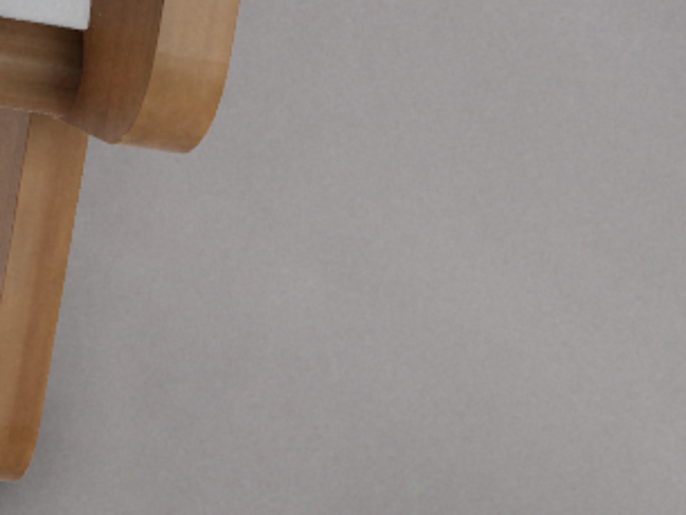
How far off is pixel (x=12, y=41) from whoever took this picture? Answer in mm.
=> roughly 248 mm
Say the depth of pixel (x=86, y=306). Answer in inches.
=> roughly 13.5 in
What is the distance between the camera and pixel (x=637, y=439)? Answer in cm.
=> roughly 38.8 cm
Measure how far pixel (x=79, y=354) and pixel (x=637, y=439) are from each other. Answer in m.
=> roughly 0.133 m
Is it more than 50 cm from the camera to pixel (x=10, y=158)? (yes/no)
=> no
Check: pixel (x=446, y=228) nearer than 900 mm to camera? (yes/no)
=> yes
